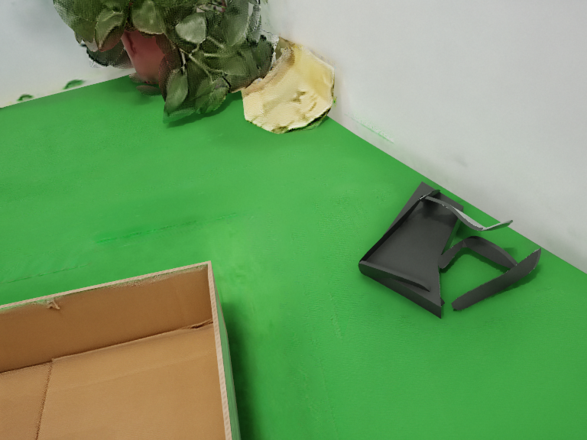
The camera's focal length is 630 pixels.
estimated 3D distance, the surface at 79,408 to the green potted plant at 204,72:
62.9 centimetres
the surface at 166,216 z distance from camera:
82.0 centimetres
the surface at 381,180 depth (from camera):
82.0 centimetres
